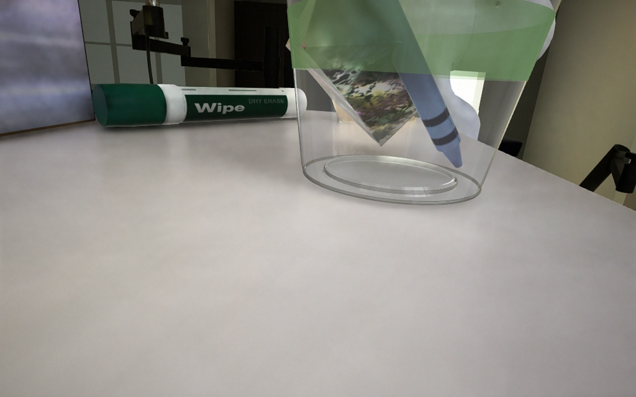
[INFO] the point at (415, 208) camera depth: 0.088 m
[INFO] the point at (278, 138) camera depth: 0.164 m
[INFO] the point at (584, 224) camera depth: 0.085 m
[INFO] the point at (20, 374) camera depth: 0.035 m
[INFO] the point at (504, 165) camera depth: 0.141 m
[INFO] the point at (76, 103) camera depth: 0.160 m
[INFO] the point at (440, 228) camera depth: 0.077 m
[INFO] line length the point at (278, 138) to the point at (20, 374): 0.137 m
